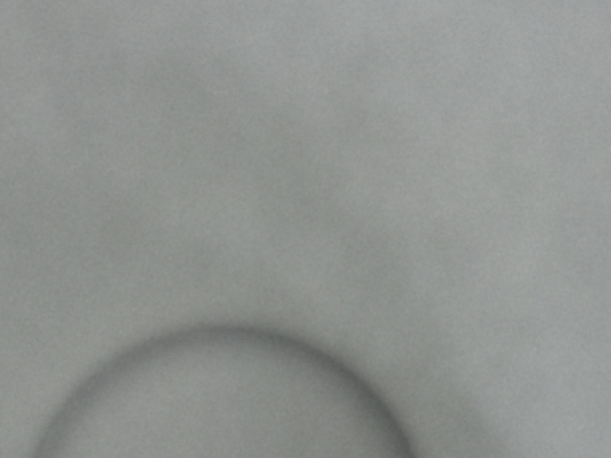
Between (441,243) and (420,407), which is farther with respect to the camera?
(420,407)

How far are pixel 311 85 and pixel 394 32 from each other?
1.3cm

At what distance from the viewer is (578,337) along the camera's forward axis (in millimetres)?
107

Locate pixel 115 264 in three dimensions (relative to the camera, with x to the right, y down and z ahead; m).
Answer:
(-0.024, 0.004, 0.140)

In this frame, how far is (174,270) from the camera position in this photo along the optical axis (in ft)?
0.487

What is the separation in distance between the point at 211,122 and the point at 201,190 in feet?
0.050

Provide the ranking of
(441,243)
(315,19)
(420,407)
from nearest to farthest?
(315,19) → (441,243) → (420,407)

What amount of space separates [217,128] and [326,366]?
0.204 feet

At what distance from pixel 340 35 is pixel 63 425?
87mm

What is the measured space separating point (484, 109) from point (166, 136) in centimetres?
3.5

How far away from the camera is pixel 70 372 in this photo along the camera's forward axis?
158 mm

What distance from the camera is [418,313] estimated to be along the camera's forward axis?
0.456 feet

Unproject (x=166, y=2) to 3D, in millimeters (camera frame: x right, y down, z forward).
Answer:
(-12, -20, 98)

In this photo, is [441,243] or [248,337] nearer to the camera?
[441,243]

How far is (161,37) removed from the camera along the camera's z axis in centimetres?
10.2

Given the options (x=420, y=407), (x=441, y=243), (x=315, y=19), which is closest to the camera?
(x=315, y=19)

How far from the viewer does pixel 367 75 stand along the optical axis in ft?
0.344

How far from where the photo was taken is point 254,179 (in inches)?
5.02

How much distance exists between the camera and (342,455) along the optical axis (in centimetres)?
16.5

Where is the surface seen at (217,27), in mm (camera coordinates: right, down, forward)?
(-8, -18, 102)

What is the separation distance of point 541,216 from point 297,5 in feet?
0.099

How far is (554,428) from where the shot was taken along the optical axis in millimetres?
116
